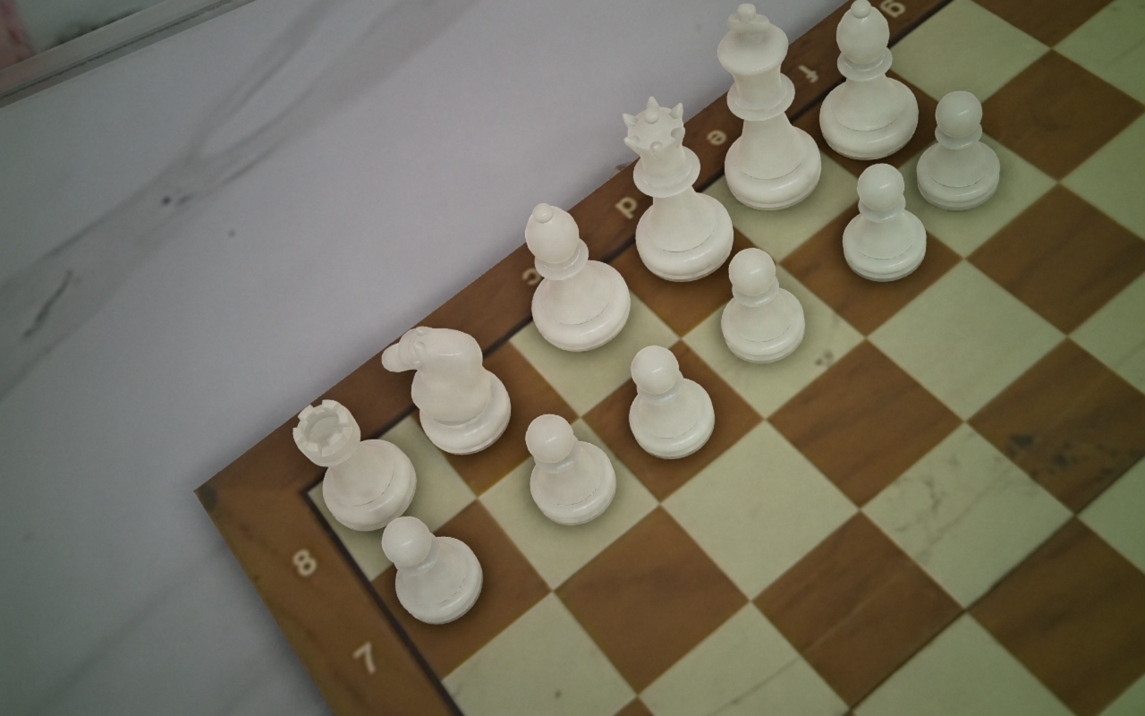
* **the white pawn near column 448, row 569 depth estimate:** 23.0 centimeters
* **Distance (the white pawn near column 448, row 569, the white rook near column 377, row 480):** 2.5 centimeters
* **breadth of the white pawn near column 448, row 569:** 1.5 centimeters
